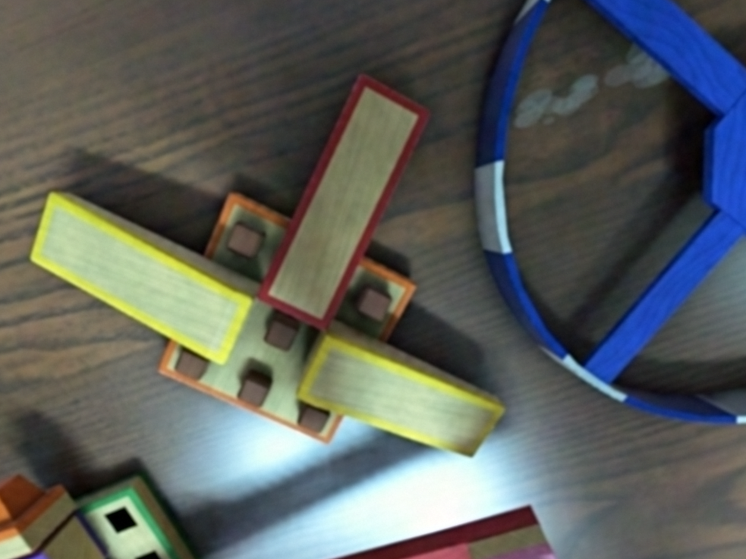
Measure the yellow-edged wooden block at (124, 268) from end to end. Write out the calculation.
Real span ~ 9.8 cm
Endpoints: (39, 228), (246, 327)
Apparent span = sqrt((246 - 39)**2 + (327 - 228)**2) = 229 px
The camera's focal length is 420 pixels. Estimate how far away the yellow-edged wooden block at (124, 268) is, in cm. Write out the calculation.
Distance = focal length * real span / apparent span = 420 * 9.8 / 229 = 18.0 cm
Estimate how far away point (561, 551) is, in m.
0.257
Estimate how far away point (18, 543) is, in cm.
19.5
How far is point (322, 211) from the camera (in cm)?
16.4
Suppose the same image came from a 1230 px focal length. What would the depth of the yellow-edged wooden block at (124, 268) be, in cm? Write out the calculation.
Distance = focal length * real span / apparent span = 1230 * 9.8 / 229 = 52.6 cm
